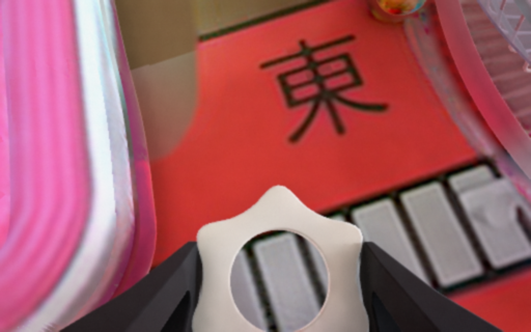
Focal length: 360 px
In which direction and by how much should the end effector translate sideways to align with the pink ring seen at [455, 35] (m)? 0.079 metres to the right
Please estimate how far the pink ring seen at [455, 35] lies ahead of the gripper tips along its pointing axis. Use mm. approximately 88 millimetres
